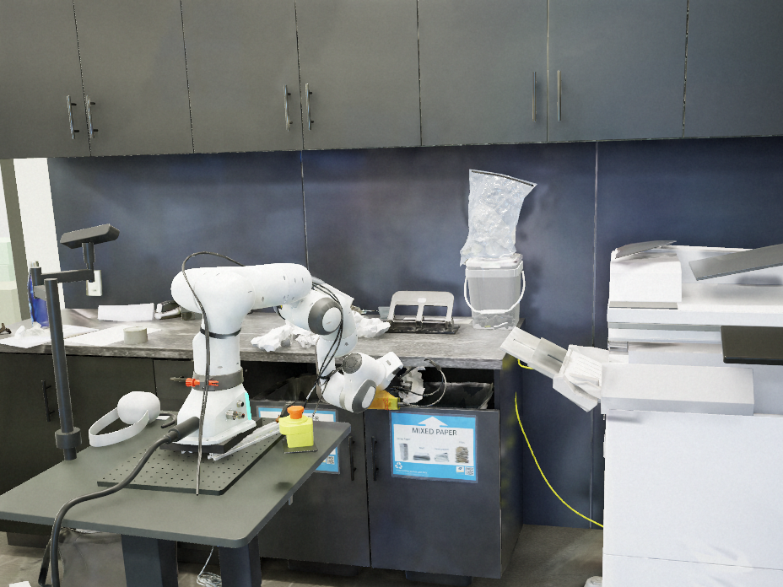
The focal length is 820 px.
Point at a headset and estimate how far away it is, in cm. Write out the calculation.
Pixel: (144, 403)
Opposite edges: (92, 446), (155, 394)
Span in pixels = √((155 − 92)² + (446 − 394)²) = 82 px
Actual span ≈ 22.3 cm
Distance from the camera = focal length × actual span / span in pixels = 820 × 22.3 / 82 = 223.0 cm
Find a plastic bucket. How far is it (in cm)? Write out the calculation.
Pixel: (495, 291)
Opposite edges: (494, 268), (494, 329)
Span in pixels = 329 − 268 = 61 px
Actual span ≈ 23.1 cm
Distance from the camera = focal length × actual span / span in pixels = 820 × 23.1 / 61 = 310.5 cm
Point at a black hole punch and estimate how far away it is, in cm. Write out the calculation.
Pixel: (437, 298)
Opposite edges: (389, 311), (452, 313)
Span in pixels = √((452 − 389)² + (313 − 311)²) = 63 px
Actual span ≈ 23.4 cm
Distance from the camera = focal length × actual span / span in pixels = 820 × 23.4 / 63 = 304.6 cm
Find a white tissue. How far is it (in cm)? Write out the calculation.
Pixel: (280, 340)
Opposite edges: (253, 346), (292, 333)
Span in pixels = √((292 − 253)² + (346 − 333)²) = 41 px
Actual span ≈ 13.9 cm
Distance from the camera = focal length × actual span / span in pixels = 820 × 13.9 / 41 = 278.0 cm
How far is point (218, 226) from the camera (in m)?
3.40
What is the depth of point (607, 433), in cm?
228.4
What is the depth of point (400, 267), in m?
3.26
